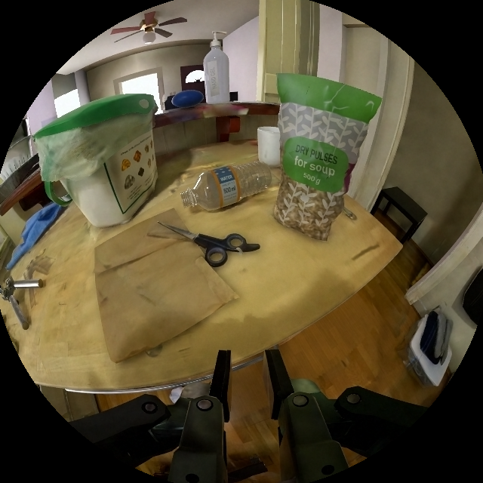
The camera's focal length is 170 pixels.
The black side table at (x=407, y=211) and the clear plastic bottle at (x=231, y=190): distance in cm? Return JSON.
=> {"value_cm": 184.0}
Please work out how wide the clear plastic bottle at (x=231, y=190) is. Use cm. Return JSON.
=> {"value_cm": 6.2}
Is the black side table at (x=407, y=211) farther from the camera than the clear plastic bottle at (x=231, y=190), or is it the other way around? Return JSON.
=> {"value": "black side table"}
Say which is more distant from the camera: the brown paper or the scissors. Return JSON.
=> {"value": "scissors"}
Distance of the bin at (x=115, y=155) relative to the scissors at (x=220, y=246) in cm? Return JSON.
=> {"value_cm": 21.8}
